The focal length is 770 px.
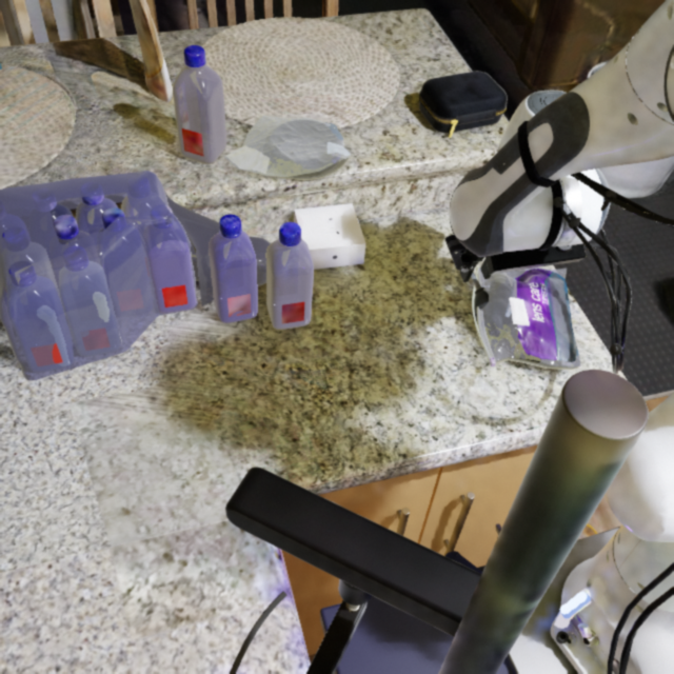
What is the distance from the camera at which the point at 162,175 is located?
1.207 m

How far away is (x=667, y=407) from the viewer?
2.086ft

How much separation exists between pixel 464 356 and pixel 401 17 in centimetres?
79.6

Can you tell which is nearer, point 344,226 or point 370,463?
point 370,463

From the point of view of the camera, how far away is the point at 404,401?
3.591ft

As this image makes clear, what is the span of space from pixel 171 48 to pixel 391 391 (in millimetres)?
803

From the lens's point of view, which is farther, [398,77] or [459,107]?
[398,77]

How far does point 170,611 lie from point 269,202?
0.650 meters

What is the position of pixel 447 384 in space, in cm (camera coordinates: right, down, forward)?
(15.9, 6.9, 111.8)

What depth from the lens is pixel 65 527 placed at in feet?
3.104

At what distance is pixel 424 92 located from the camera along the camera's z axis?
1.311 metres

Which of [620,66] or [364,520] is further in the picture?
[620,66]

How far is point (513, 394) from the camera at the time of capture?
3.653 ft

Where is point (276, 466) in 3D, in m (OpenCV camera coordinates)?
(-0.080, 0.170, 1.017)

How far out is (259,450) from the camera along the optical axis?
3.382 feet

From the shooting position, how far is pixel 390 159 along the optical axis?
126.4cm

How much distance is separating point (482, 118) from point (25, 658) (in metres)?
1.038
